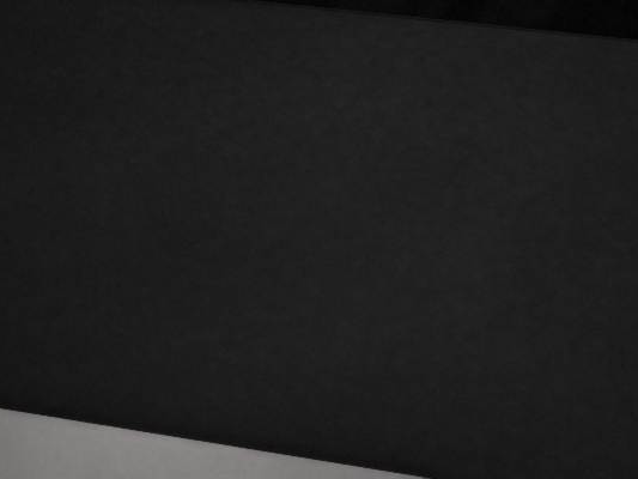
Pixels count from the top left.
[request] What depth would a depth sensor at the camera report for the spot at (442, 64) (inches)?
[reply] approximately 11.0 inches
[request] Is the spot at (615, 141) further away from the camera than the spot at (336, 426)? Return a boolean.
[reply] true
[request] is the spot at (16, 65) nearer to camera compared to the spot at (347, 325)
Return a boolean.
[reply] false
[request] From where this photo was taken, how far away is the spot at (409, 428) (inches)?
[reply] approximately 8.1 inches
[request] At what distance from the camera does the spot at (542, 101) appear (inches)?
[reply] approximately 10.6 inches
